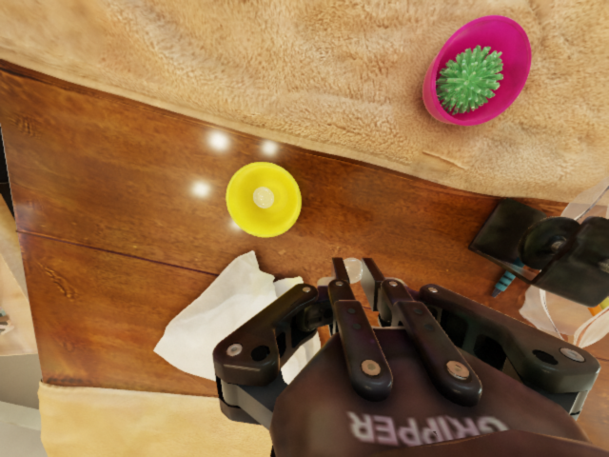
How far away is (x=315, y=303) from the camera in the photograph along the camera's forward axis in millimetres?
114

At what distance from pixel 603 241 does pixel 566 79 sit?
127 millimetres

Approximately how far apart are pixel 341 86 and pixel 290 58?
0.044m

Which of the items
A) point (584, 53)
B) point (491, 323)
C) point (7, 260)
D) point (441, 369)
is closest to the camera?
point (441, 369)

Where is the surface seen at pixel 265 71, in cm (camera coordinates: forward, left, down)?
(17.3, 3.0, -12.4)

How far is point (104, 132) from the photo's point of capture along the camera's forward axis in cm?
19.6

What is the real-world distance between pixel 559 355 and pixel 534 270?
20.2cm

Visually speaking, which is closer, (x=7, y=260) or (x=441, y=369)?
(x=441, y=369)

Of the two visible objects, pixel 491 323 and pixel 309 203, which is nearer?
pixel 491 323

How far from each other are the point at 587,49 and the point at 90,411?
0.621 m

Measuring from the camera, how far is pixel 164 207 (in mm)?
213

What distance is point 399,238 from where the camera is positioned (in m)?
0.213

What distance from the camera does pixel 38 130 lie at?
198 millimetres

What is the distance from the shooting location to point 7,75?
0.611ft

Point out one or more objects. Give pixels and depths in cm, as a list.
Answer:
- green ball (470, 84): 14.2 cm
- black clamp (508, 237): 20.6 cm
- yellow container (250, 216): 19.9 cm

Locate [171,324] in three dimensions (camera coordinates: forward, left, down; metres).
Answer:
(0.242, 0.147, 0.106)

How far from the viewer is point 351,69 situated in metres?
0.170

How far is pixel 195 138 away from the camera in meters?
0.195
